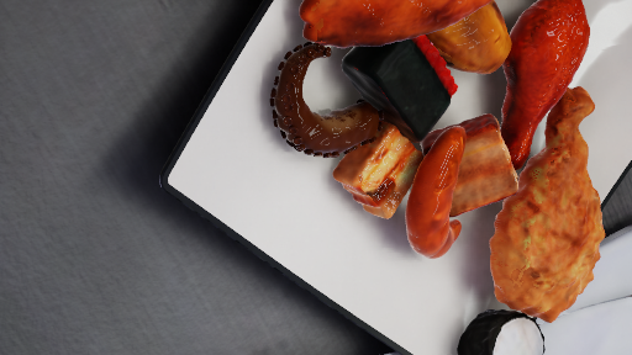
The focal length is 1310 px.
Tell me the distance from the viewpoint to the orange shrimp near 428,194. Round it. 52 cm
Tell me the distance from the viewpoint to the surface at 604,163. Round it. 60 cm
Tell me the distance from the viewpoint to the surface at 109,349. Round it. 50 cm
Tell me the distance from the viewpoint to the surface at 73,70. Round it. 46 cm
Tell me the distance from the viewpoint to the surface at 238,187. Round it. 49 cm
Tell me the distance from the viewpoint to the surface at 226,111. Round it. 47 cm
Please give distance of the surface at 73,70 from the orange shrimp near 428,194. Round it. 15 cm
